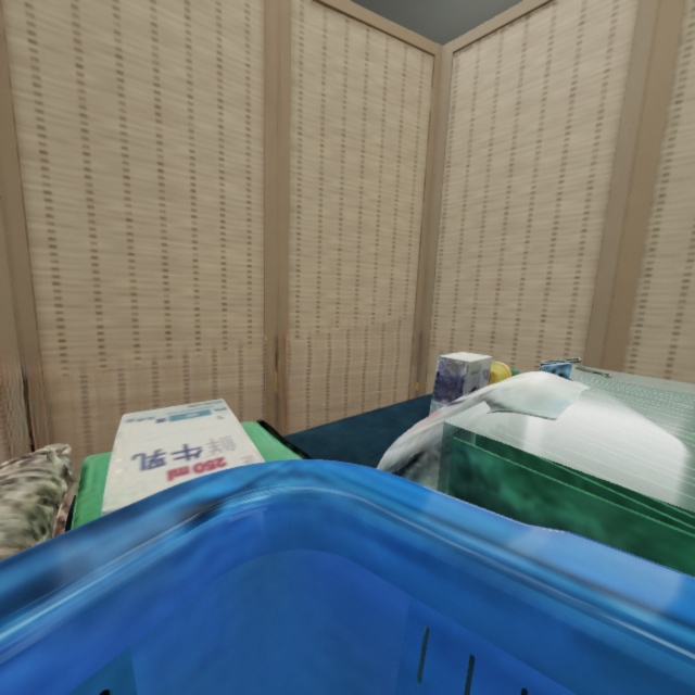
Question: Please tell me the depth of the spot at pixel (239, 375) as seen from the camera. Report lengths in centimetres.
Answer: 77.0

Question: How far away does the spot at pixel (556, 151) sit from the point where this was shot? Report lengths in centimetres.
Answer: 74.6

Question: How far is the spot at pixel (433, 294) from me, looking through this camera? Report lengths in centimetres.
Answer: 98.0

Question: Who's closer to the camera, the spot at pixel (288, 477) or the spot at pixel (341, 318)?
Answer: spot at pixel (288, 477)

